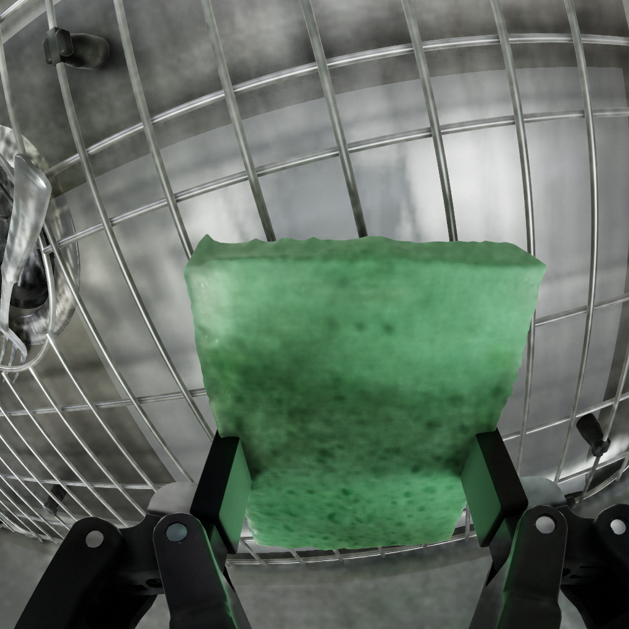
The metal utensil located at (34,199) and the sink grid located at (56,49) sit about 5.0 cm from each other.
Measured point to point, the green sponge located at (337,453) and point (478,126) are 10.1 cm apart.
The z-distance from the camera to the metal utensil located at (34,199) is 9.9 cm.
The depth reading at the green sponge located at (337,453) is 9.9 cm.
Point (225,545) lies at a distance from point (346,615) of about 17.7 cm.
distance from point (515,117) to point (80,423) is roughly 26.6 cm
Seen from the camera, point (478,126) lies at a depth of 9.3 cm.
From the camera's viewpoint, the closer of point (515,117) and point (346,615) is point (515,117).
